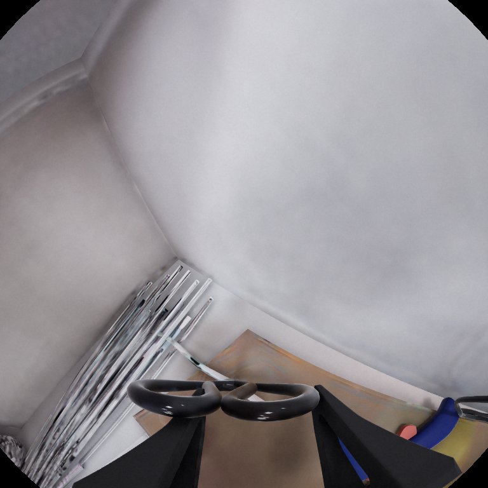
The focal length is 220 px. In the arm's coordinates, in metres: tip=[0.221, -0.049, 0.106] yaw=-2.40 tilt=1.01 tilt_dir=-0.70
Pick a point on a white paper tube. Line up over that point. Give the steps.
White paper tube: pixel (220, 376)
Where the gripper would land: (275, 404)
Error right in the image ≈ -0.050 m
Error up in the image ≈ 0.028 m
Image right, in the arm's axes = (cos(yaw), sin(yaw)) = (cos(-2.40), sin(-2.40)) = (-0.737, -0.675)
Image up, in the arm's axes = (-sin(yaw), cos(yaw)) = (0.675, -0.737)
Move = error right × image right + error up × image up = -0.050 × (-0.737, -0.675) + 0.028 × (0.675, -0.737) = (0.056, 0.013) m
Target = tip + move = (0.221, -0.049) + (0.056, 0.013) = (0.277, -0.036) m
Length of the move = √(0.056² + 0.013²) = 0.057 m
Lined up already (within 0.02 m)? 0.057 ≥ 0.02, so no
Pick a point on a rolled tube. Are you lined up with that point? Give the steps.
Rolled tube: pixel (114, 350)
Where the gripper would land: (275, 404)
Error right in the image ≈ -0.205 m
Error up in the image ≈ 0.052 m
Image right, in the arm's axes = (cos(yaw), sin(yaw)) = (cos(-2.40), sin(-2.40)) = (-0.737, -0.675)
Image up, in the arm's axes = (-sin(yaw), cos(yaw)) = (0.675, -0.737)
Move = error right × image right + error up × image up = -0.205 × (-0.737, -0.675) + 0.052 × (0.675, -0.737) = (0.186, 0.100) m
Target = tip + move = (0.221, -0.049) + (0.186, 0.100) = (0.407, 0.051) m
Length of the move = √(0.186² + 0.100²) = 0.211 m
Lined up (within 0.02 m)? 0.211 ≥ 0.02, so no
